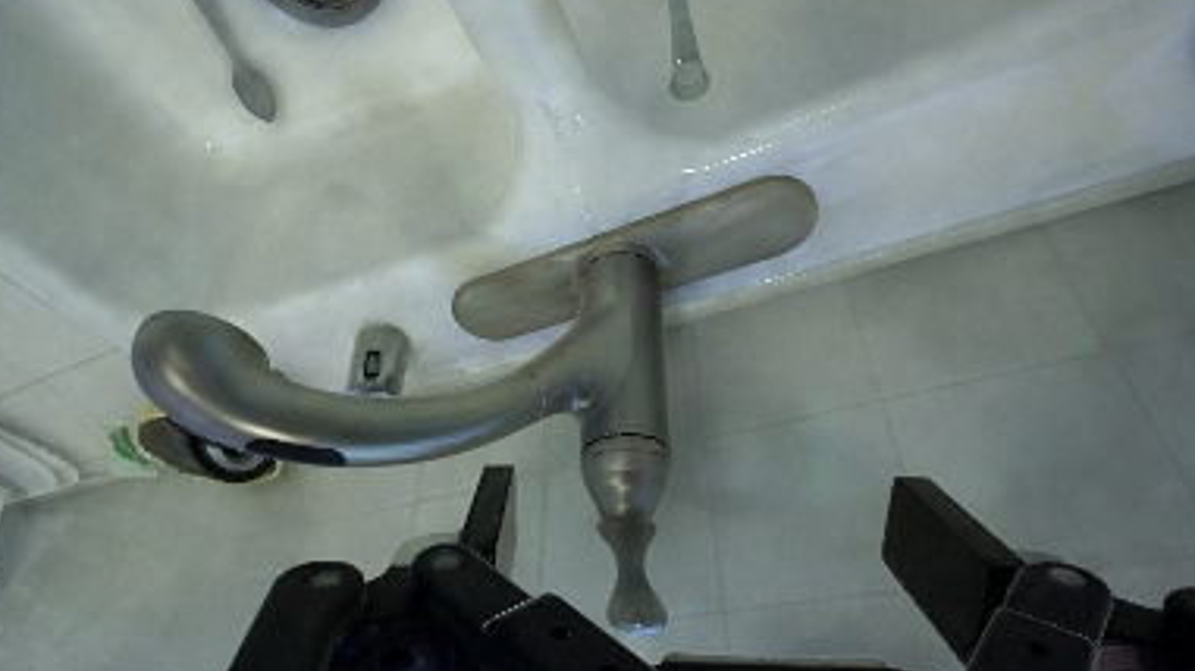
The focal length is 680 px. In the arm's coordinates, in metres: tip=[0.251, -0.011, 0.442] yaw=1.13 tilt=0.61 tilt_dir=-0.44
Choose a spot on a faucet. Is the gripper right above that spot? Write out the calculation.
Faucet: pixel (224, 387)
Going straight down, the gripper lands: above the image
Offset right in the image ≈ -0.177 m
Offset up in the image ≈ -0.077 m
Image right, in the arm's axes = (cos(yaw), sin(yaw)) = (cos(1.13), sin(1.13)) = (0.427, 0.904)
Image up, in the arm's axes = (-sin(yaw), cos(yaw)) = (-0.904, 0.427)
Move = offset right × image right + offset up × image up = -0.177 × (0.427, 0.904) + (-0.077) × (-0.904, 0.427) = (-0.006, -0.193) m
New position = tip + move = (0.251, -0.011) + (-0.006, -0.193) = (0.245, -0.204) m
Distance to move = √((-0.006)² + (-0.193)²) = 0.193 m
Lined up (within 0.02 m)? 0.193 ≥ 0.02, so no
